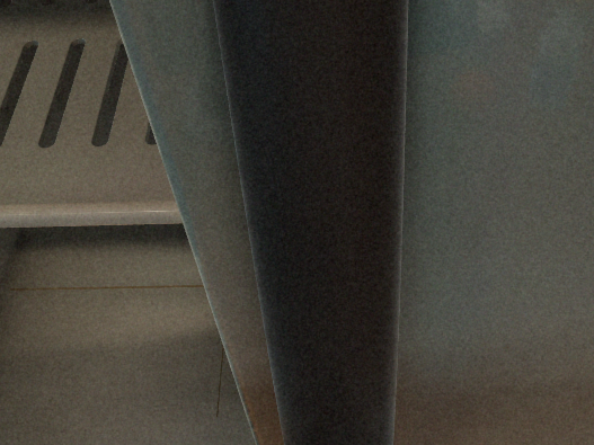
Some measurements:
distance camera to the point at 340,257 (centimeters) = 8.7
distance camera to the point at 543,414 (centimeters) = 18.0
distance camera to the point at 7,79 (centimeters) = 27.1
